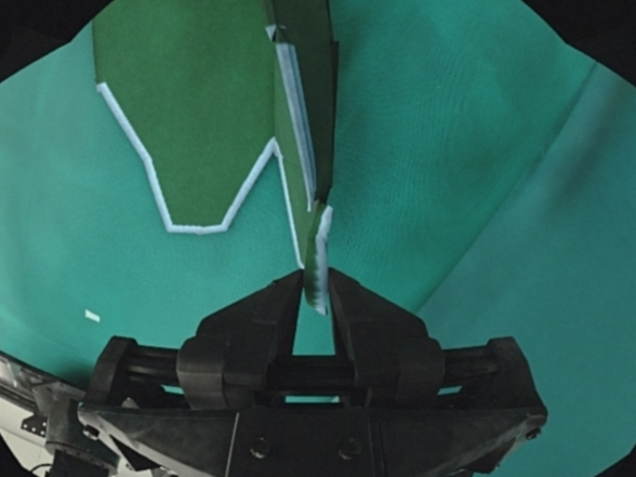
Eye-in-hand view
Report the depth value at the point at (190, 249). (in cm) around 26.3cm
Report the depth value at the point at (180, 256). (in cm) around 26.4cm
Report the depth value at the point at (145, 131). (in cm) around 19.9cm
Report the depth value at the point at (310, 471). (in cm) around 4.0cm
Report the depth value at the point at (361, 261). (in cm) around 31.2cm
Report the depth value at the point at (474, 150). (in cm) around 27.3cm
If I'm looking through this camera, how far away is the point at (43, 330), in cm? around 26.0cm
